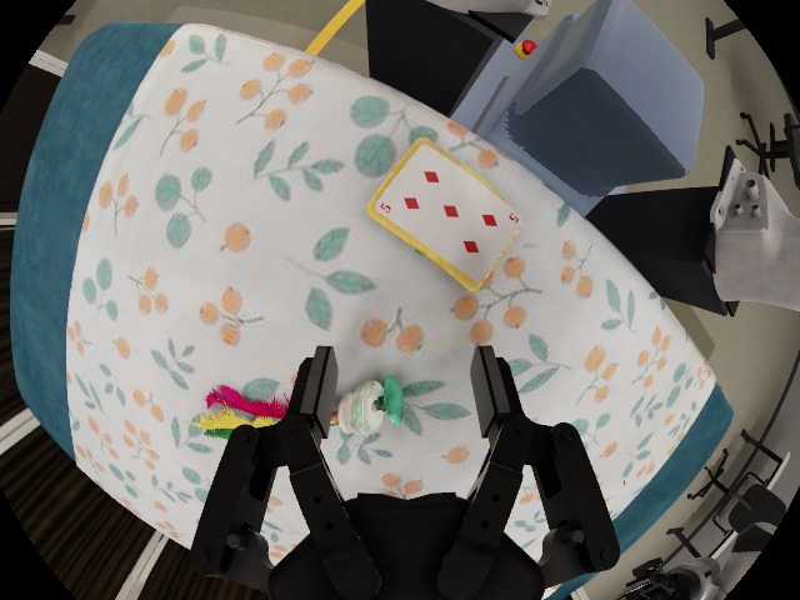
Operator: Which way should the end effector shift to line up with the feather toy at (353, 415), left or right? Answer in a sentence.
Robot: I'm going with left.
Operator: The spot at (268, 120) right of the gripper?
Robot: No
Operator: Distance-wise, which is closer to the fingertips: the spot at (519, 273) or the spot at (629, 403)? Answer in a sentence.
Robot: The closer one is the spot at (519, 273).
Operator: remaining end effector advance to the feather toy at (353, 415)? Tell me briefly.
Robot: The feather toy at (353, 415): 2.1 cm.
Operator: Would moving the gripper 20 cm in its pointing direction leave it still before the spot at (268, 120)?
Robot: No
